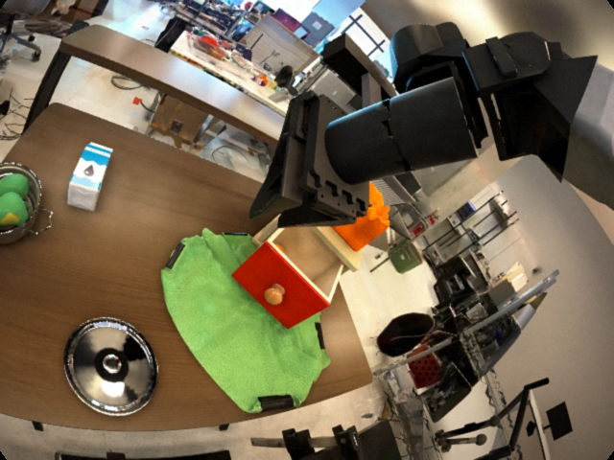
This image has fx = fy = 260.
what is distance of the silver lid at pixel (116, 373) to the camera ~171 mm
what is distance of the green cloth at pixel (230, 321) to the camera ~305 mm
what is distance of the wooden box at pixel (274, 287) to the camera ~321 mm
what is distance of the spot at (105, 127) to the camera ~322 mm
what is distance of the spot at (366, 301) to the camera ~2005 mm
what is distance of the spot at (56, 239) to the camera ~193 mm
